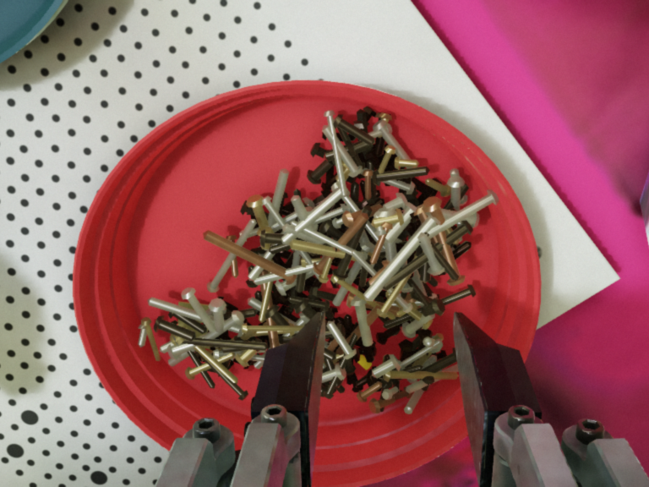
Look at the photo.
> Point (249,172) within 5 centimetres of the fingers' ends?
No.
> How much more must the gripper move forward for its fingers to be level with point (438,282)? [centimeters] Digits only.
3.1
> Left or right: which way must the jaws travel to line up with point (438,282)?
right
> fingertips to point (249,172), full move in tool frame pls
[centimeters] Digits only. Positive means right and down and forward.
(-4.2, -3.5, 3.1)
